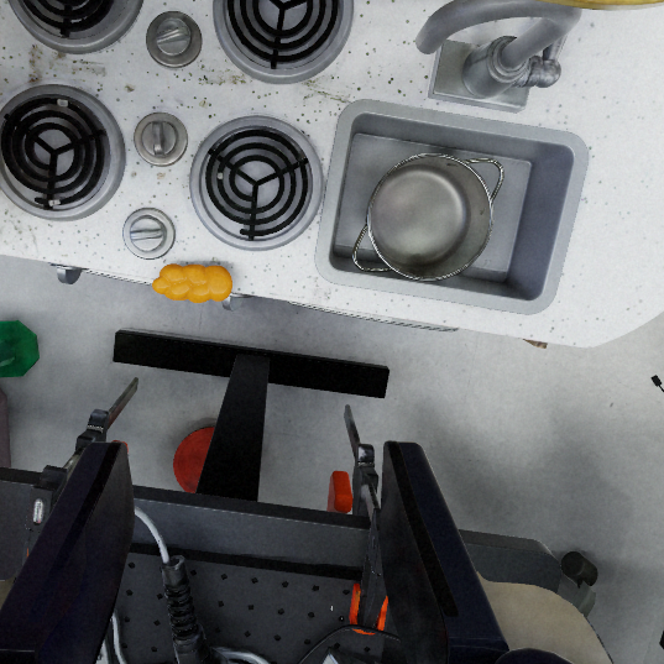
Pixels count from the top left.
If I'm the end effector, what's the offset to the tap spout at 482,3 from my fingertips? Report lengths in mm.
133 millimetres right, 126 millimetres up, 274 millimetres forward
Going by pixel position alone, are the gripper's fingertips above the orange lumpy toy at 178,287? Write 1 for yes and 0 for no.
0
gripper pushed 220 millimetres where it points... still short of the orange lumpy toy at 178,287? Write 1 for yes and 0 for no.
1
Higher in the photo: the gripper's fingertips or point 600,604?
the gripper's fingertips
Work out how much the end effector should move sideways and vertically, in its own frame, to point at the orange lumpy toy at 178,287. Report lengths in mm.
93 millimetres left, 108 millimetres down
